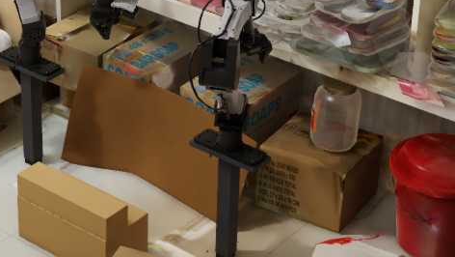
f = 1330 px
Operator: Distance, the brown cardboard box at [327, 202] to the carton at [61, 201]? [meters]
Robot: 0.76
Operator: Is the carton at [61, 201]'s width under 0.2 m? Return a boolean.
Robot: true
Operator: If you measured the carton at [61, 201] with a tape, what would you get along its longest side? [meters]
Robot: 0.35
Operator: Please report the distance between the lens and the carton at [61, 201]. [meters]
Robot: 3.57
